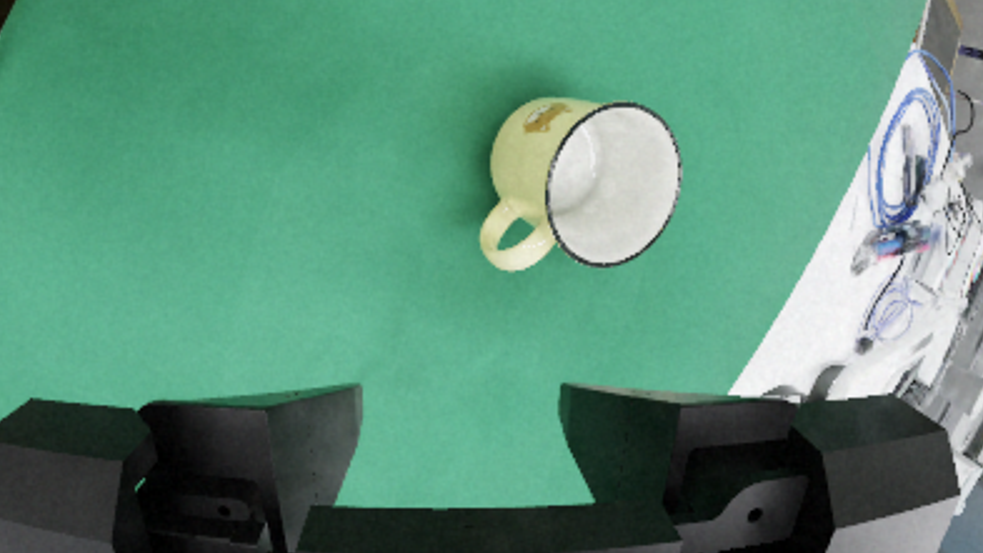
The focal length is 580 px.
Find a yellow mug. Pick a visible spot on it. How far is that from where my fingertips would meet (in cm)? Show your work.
Where the fingertips would meet: pixel (461, 396), depth ≈ 17.2 cm
Yellow mug: pixel (541, 178), depth ≈ 30.2 cm
Ahead = object depth - fingertip depth = 30.2 - 17.2 = 13.0 cm
Right of the fingertips ≈ 4.8 cm
Down from the fingertips ≈ -9.2 cm
Straight-line distance = sqrt(ahead^2 + right^2 + down^2) = sqrt(13.0^2 + 4.8^2 + (-9.2)^2) = 16.6 cm
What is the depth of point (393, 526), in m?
0.07
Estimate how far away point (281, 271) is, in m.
0.35
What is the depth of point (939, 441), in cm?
7.5
